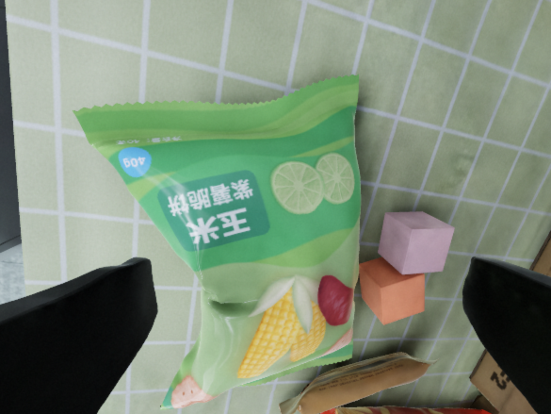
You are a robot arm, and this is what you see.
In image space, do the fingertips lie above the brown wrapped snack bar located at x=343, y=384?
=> yes
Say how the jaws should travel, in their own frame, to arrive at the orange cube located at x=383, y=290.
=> right 0.059 m / down 0.060 m / forward 0.097 m
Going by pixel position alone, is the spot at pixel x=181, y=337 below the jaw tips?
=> yes
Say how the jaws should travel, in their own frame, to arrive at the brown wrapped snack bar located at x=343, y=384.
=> right 0.036 m / down 0.148 m / forward 0.102 m
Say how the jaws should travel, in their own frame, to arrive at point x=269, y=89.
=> left 0.019 m / up 0.072 m / forward 0.105 m
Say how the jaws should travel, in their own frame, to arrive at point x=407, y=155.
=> right 0.078 m / up 0.031 m / forward 0.132 m
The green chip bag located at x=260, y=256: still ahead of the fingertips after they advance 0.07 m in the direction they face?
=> no
